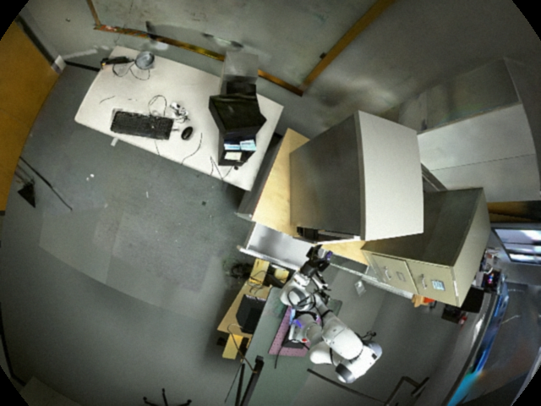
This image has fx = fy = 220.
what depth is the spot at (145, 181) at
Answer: roughly 1.86 metres
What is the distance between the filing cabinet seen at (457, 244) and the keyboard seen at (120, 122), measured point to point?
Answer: roughly 2.21 metres
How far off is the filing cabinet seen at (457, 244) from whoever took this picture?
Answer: roughly 0.85 metres
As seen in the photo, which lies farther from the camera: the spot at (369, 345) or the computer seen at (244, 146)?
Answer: the computer seen at (244, 146)
